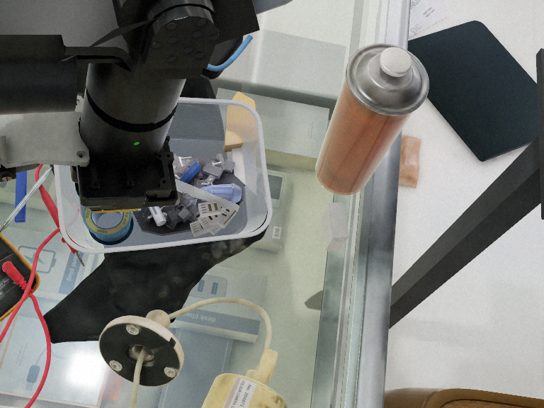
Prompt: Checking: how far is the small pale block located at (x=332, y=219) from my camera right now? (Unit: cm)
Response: 58.2 centimetres.

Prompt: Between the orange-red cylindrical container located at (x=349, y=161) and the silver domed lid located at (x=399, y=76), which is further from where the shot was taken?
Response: The orange-red cylindrical container.

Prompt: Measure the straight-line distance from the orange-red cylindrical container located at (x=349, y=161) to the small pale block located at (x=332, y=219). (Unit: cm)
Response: 5.5 centimetres.

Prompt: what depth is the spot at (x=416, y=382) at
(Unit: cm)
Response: 138.2 centimetres.

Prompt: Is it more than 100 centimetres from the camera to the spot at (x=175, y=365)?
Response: No.

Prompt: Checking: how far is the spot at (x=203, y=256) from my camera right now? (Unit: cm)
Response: 58.0 centimetres.

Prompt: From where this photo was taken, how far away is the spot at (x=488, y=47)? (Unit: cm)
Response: 176.1 centimetres.

